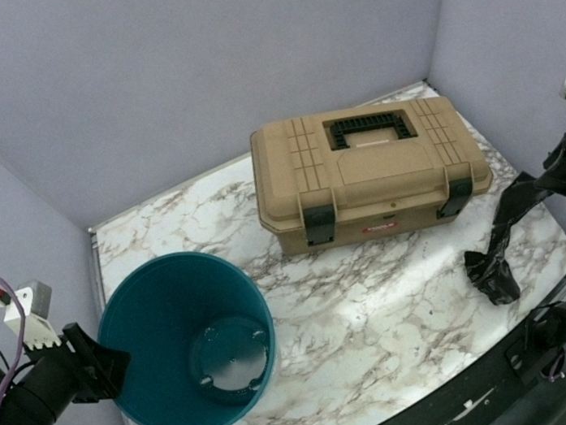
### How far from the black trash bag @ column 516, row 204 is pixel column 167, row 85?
approx. 825 mm

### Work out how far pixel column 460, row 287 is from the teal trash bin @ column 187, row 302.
approx. 549 mm

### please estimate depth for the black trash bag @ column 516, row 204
approx. 606 mm

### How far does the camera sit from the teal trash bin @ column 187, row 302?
approx. 529 mm

